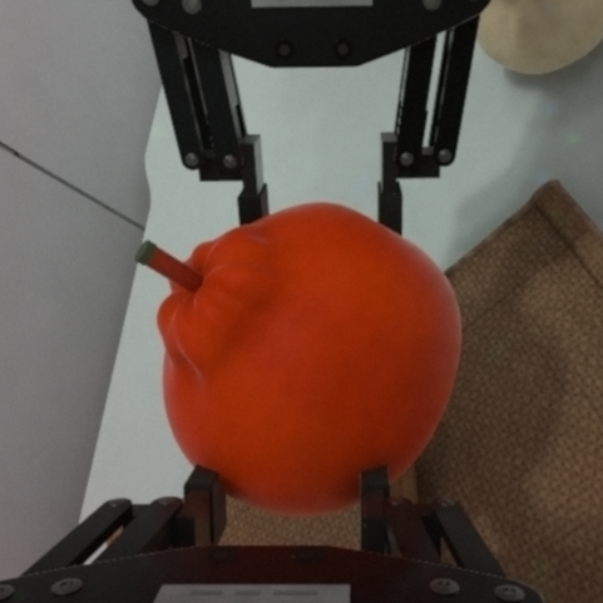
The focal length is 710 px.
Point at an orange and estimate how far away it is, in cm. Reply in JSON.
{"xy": [306, 349], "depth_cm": 16.0}
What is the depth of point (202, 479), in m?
0.17
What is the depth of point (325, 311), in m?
0.16
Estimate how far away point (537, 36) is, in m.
0.32
